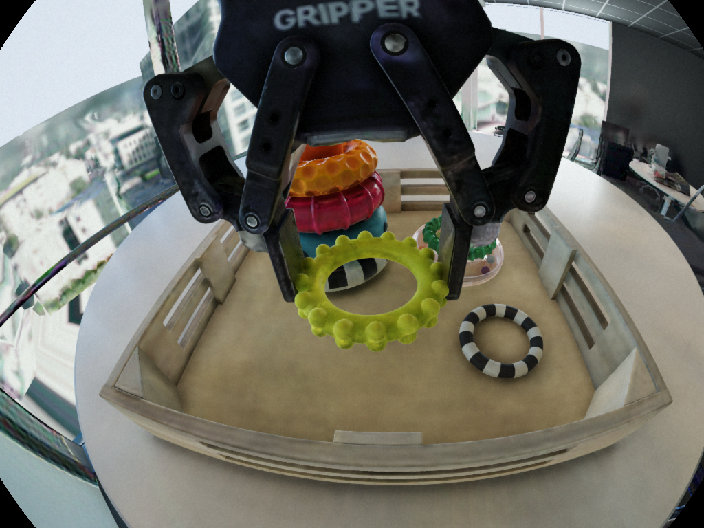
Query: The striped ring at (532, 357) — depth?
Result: 145mm.
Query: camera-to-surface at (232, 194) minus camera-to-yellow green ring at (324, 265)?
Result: -33mm.
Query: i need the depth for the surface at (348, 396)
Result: 153mm.
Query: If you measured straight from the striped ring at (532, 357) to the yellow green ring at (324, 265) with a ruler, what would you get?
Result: 138mm.
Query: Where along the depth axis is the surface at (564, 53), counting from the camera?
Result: 48mm.
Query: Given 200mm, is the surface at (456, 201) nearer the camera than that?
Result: Yes.
